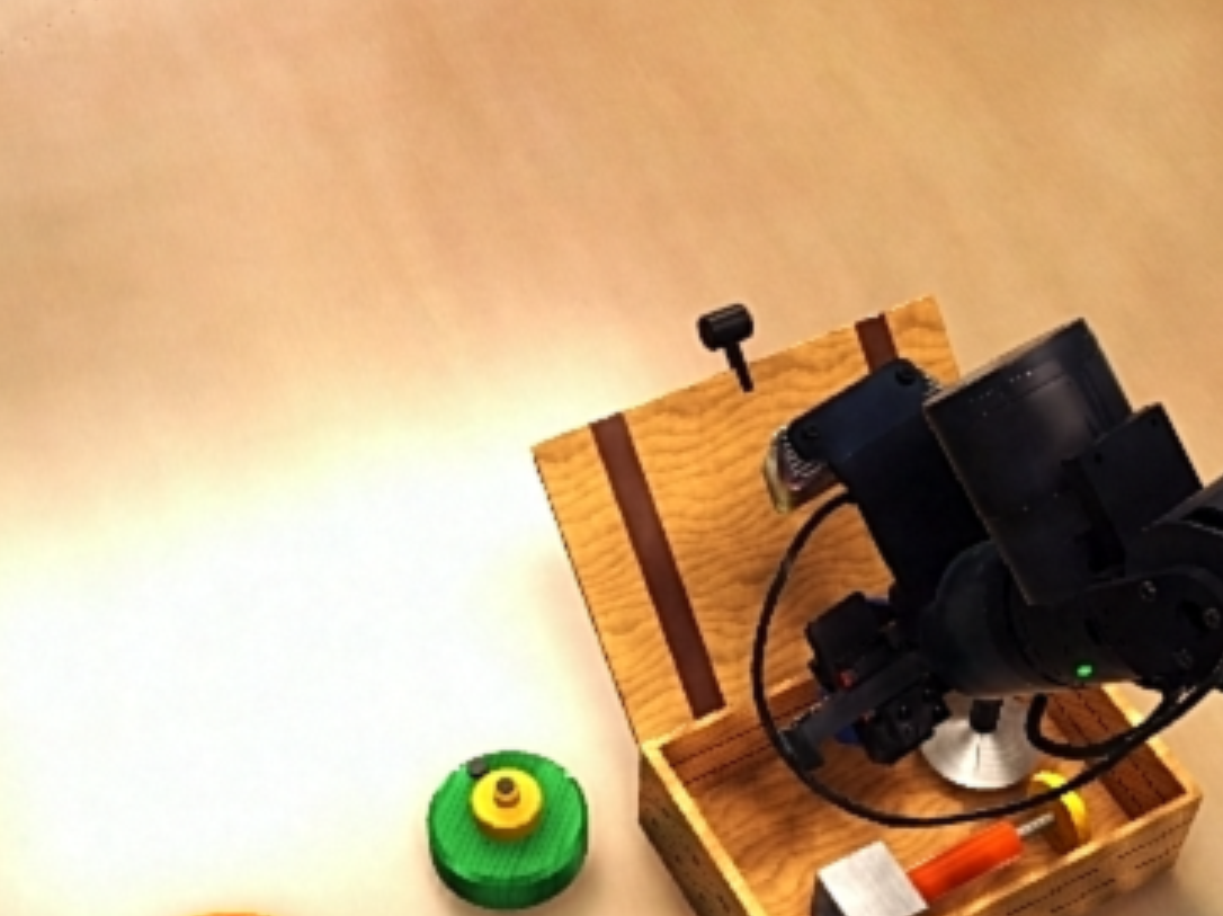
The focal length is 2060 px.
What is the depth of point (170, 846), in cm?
90.6
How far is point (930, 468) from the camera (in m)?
0.745
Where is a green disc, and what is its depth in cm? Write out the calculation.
Position in the image: (532, 816)
Edge pixels: (506, 750), (506, 909)
Span in the image = 909 - 750 = 159 px
Physical span: about 7.2 cm
Distance from the camera = focal length * physical span / span in the image = 2060 * 7.2 / 159 = 93.3 cm
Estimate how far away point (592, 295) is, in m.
1.136
